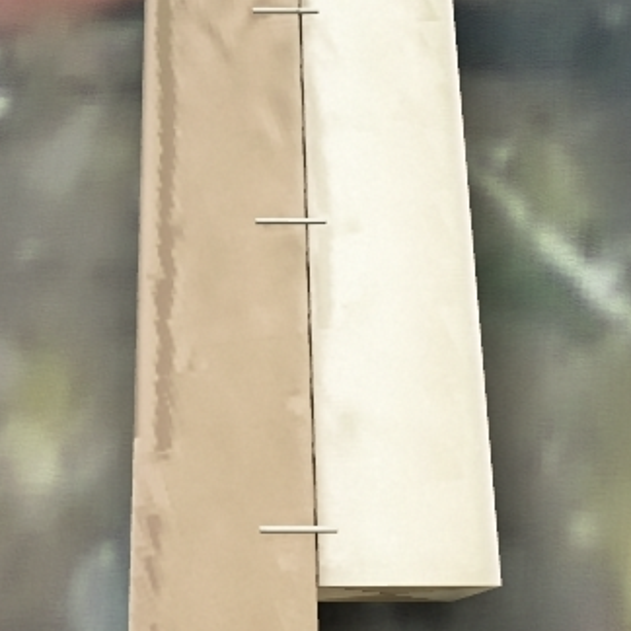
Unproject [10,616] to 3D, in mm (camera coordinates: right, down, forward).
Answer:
(-48, 48, 123)

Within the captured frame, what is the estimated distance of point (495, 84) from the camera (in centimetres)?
17.4

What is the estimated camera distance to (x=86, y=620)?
0.407 feet

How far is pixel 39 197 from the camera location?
6.06 inches

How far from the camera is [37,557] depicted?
12.7cm

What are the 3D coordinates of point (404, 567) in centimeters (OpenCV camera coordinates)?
(1.2, 3.4, 10.9)

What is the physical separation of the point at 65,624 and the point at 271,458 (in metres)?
0.045

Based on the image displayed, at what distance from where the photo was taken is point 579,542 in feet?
0.456

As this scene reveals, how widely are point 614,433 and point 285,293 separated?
64 mm

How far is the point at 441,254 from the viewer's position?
129mm

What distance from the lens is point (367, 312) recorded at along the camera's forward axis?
0.124 meters

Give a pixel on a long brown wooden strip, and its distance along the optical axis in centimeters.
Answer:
[263, 402], 11.7 centimeters

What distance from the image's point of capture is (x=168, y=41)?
5.49 inches

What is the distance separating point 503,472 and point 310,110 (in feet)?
0.217
